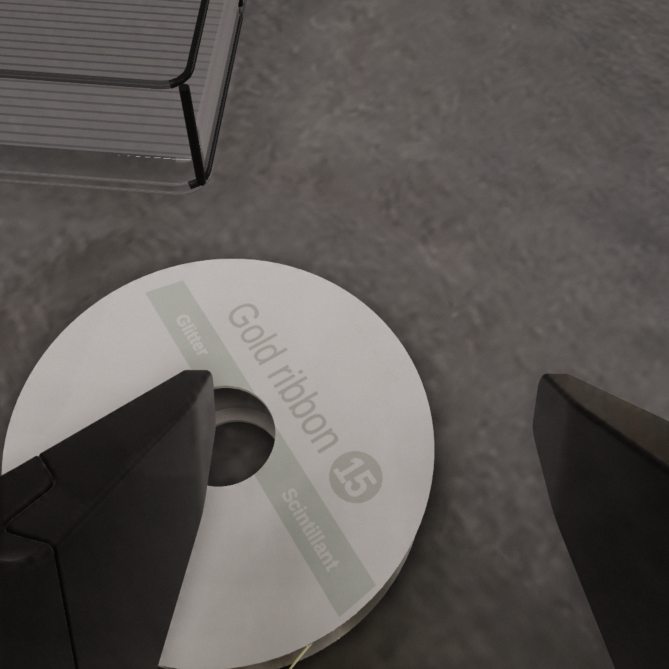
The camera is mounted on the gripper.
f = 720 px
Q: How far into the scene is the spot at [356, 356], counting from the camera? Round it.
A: 15 centimeters
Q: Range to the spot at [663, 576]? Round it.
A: 7 centimeters
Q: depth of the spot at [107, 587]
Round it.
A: 7 centimeters
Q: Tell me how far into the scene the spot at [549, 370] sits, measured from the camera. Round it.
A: 17 centimeters
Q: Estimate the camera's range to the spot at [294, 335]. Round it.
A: 15 centimeters
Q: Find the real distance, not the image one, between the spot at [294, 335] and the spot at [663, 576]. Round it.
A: 9 centimeters
